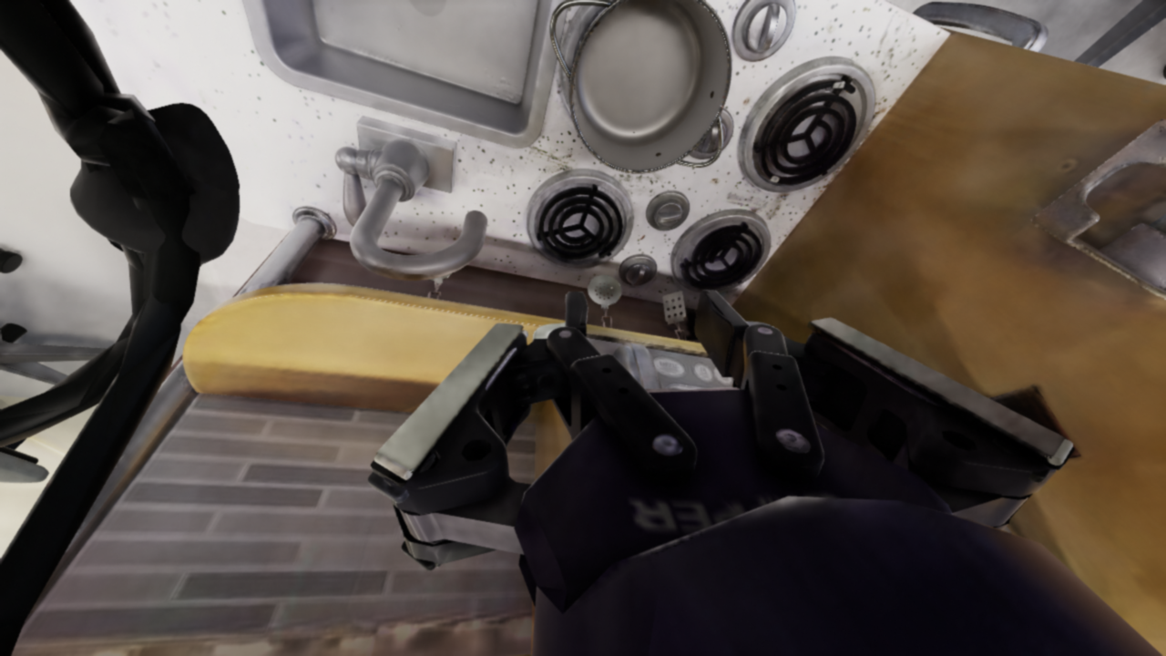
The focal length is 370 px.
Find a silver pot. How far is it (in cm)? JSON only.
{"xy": [660, 83], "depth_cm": 34.8}
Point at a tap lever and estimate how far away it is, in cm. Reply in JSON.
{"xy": [352, 162], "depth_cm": 35.2}
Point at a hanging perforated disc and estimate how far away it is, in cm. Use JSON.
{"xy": [609, 280], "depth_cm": 46.6}
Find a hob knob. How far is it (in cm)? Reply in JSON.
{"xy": [775, 17], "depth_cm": 31.8}
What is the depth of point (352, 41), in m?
0.38
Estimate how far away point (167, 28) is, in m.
0.31
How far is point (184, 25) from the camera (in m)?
0.31
